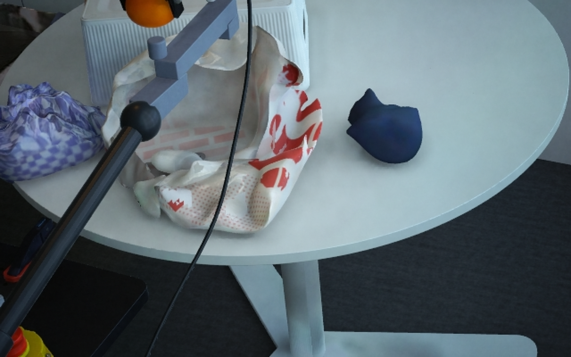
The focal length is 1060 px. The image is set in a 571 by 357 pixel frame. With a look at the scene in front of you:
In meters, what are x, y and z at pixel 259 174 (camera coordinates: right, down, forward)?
(-0.038, -0.006, 1.542)

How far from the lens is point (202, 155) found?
5.473 ft

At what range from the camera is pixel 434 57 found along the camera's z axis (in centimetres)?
185.2

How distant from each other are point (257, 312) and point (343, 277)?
0.763 feet

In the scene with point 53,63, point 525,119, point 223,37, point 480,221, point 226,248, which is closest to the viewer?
point 223,37

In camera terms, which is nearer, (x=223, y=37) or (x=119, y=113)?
(x=223, y=37)

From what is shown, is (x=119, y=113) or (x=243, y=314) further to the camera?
(x=243, y=314)

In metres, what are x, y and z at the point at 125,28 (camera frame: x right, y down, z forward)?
(-0.265, -0.248, 1.743)

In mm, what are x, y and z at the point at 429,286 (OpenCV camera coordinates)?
(335, 250, 2453)

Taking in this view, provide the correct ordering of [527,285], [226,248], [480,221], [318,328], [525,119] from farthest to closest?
1. [480,221]
2. [527,285]
3. [318,328]
4. [525,119]
5. [226,248]

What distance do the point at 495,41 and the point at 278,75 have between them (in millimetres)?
473

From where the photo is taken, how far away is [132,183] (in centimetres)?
162.0

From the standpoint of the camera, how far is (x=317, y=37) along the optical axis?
194.7 centimetres

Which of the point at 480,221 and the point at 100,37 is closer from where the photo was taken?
the point at 100,37

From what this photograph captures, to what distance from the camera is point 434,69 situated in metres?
1.82

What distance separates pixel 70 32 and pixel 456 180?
872 mm

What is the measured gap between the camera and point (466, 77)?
179.3 cm

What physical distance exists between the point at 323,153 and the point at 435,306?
2.824ft

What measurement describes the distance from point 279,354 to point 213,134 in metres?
0.75

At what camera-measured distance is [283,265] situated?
2.13 m

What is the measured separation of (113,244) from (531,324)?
3.735 ft

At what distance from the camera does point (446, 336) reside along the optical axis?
230.1 centimetres

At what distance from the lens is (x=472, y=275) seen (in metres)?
2.47
